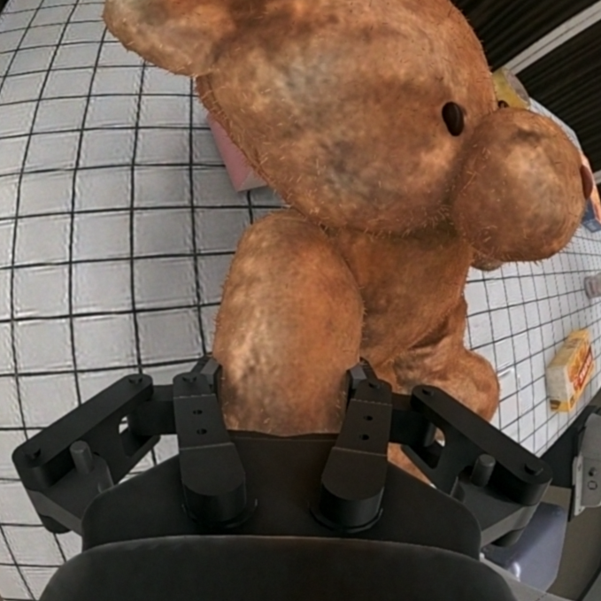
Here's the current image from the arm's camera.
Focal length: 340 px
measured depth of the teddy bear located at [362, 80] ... 8.9 cm
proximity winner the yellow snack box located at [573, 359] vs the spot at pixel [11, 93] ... the spot at pixel [11, 93]
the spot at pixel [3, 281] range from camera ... 18.0 cm
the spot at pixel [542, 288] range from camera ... 44.8 cm
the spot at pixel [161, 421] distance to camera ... 10.5 cm
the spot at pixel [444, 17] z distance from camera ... 8.6 cm
